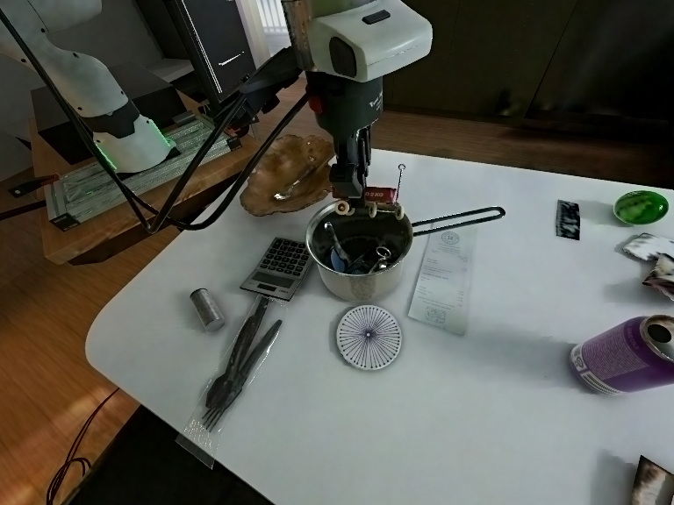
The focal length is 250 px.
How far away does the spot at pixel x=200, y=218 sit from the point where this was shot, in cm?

63.9

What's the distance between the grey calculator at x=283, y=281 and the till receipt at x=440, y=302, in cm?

27.9

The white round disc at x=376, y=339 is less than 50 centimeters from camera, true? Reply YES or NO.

YES

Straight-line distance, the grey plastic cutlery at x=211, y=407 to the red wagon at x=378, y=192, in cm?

38.4

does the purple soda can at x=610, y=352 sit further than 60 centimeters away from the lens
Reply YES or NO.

NO

